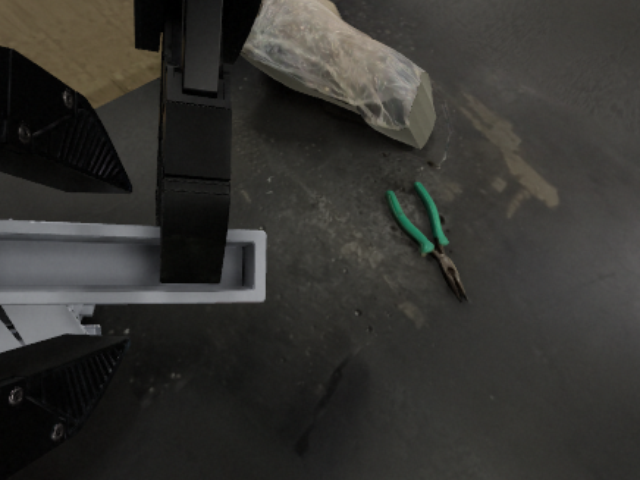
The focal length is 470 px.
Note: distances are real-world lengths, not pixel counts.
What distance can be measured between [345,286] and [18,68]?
17.07 inches

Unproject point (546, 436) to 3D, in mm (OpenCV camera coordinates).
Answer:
(256, 223, 528)

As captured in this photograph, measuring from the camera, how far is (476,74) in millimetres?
831

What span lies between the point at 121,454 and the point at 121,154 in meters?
0.302

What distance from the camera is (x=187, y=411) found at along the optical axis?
15.94 inches

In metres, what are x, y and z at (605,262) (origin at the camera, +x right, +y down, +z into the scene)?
(0.429, 0.034, 0.714)

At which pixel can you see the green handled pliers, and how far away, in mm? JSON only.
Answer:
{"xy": [442, 260], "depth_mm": 584}

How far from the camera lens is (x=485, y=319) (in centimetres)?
57.7

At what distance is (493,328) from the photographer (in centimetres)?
57.5

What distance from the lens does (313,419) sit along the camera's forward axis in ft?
1.450

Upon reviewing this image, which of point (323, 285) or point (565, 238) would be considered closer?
point (323, 285)

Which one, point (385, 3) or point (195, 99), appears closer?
point (195, 99)

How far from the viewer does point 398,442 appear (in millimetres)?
462

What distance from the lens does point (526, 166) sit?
756mm

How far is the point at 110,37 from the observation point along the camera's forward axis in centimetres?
179.6

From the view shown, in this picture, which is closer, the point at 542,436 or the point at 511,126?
the point at 542,436

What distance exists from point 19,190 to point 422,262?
0.445 meters

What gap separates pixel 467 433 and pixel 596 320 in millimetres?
286

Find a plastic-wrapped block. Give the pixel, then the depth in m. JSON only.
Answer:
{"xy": [313, 50], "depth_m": 0.543}
